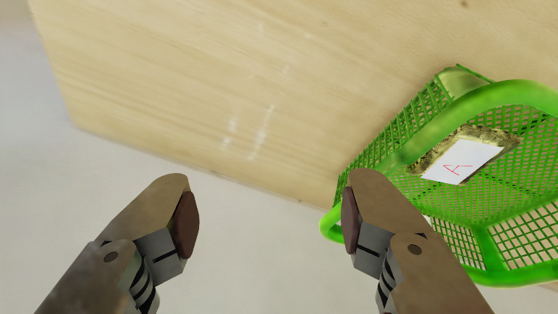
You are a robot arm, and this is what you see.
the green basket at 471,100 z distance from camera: 16.0 cm
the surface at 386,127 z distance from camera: 29.0 cm
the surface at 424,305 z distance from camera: 7.5 cm
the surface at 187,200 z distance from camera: 13.0 cm
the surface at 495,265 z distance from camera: 39.8 cm
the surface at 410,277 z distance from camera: 8.3 cm
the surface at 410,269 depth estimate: 8.6 cm
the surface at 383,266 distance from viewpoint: 10.2 cm
